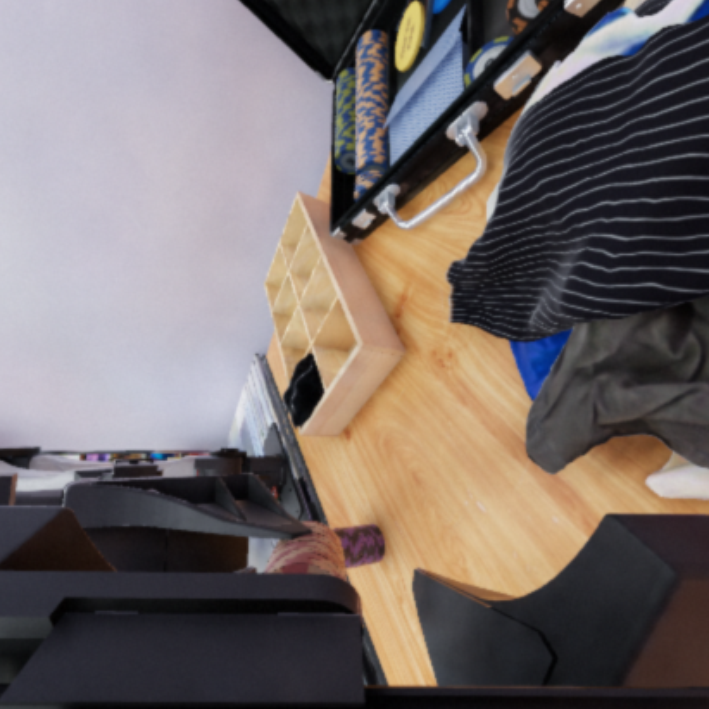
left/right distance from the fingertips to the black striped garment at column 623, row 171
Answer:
From here, 11.3 cm to the right.
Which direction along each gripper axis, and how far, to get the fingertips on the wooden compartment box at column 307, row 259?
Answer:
It's 4.2 cm to the left, 12.0 cm up and 42.2 cm forward.
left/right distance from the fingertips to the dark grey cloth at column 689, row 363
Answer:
From here, 13.8 cm to the right.
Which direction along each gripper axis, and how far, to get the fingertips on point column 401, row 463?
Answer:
The TCP reaches point column 401, row 463 after a tool-frame translation of 6.4 cm to the right, 6.5 cm down and 18.6 cm forward.
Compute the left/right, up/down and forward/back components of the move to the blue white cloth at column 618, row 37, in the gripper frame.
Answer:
Measured from the fingertips in the gripper frame, the blue white cloth at column 618, row 37 lies 11.4 cm to the right, 20.6 cm up and 7.7 cm forward.
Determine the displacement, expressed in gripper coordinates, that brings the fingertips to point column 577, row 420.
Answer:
The fingertips will meet point column 577, row 420 after a gripper-frame move of 11.8 cm to the right, 5.2 cm up and 4.4 cm forward.
